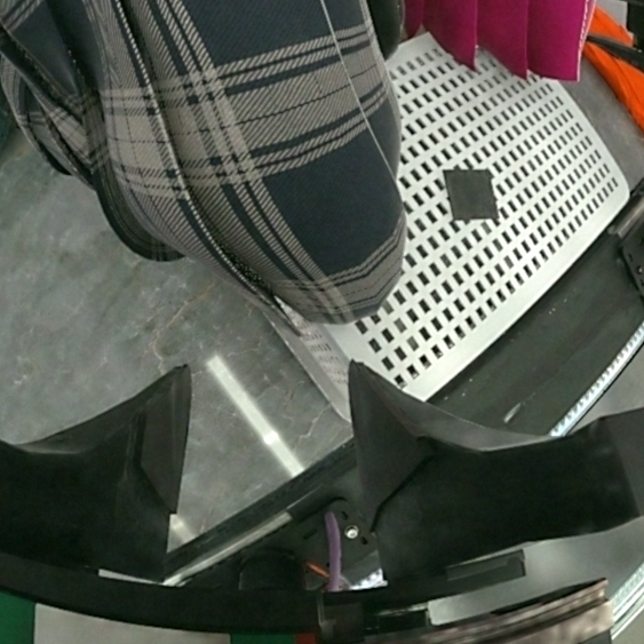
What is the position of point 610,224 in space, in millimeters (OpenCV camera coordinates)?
(363, -120, 399)

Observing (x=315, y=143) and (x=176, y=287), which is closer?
(x=315, y=143)

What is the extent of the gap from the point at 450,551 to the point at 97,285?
35.5cm

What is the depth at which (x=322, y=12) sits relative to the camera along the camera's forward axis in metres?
0.084

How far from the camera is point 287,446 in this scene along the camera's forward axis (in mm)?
341

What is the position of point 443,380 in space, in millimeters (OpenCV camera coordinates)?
(78, 37, 245)

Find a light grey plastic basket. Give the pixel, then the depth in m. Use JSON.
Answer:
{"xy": [607, 193], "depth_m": 0.267}

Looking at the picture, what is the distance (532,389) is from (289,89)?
378 mm

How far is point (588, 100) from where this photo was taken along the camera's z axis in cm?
39.3

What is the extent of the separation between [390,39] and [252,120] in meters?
0.184

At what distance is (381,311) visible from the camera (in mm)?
241

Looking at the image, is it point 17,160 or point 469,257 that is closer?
point 469,257

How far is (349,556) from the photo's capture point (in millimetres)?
327

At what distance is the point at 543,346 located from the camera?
37.1 cm

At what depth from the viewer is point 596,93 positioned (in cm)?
39.6

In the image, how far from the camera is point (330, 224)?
0.412 feet

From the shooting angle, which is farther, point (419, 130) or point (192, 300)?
point (192, 300)

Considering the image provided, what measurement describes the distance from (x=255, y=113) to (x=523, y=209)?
0.229m

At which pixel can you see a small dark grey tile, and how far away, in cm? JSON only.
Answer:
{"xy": [470, 193], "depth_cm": 24.8}
